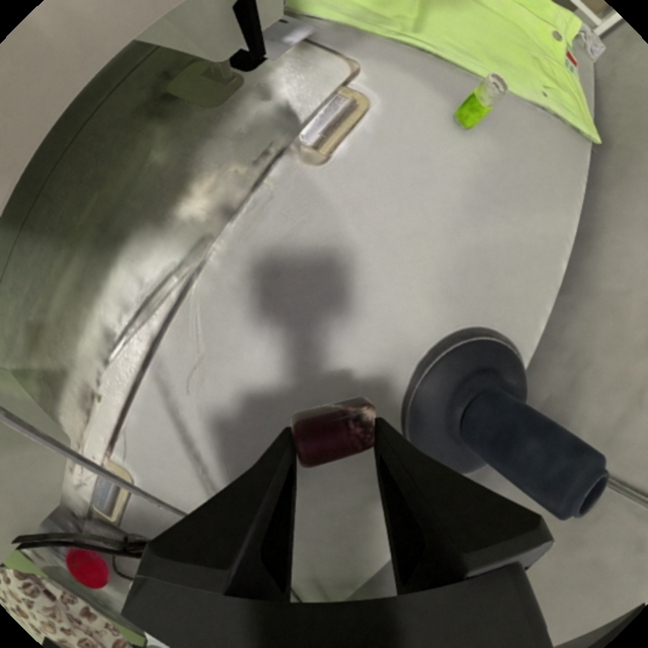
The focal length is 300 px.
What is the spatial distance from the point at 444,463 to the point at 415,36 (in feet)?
1.216

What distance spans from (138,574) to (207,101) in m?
0.252

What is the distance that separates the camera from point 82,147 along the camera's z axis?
0.496 ft

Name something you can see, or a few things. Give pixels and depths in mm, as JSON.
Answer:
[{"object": "red pincushion", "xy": [99, 569], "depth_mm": 149}, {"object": "dark blue-grey hollow cylinder", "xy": [568, 459], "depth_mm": 97}]

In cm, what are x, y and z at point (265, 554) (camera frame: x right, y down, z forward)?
(-1.9, 7.6, 7.6)

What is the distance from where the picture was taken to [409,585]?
56 mm

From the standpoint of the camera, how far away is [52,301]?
157mm

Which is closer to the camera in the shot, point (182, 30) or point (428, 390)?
point (182, 30)

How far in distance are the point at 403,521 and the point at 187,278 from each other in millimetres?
171

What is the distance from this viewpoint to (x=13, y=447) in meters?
0.093

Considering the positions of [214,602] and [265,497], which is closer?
[214,602]

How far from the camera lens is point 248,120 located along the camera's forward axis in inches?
6.61

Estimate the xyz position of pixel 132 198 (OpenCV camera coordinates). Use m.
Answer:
(-0.133, -0.087, 0.161)

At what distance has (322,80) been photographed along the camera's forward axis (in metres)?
0.172

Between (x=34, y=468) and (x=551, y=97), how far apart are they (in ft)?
1.902

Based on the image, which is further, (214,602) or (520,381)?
(520,381)

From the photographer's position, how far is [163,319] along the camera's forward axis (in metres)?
0.169

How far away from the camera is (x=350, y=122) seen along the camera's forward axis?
0.574ft
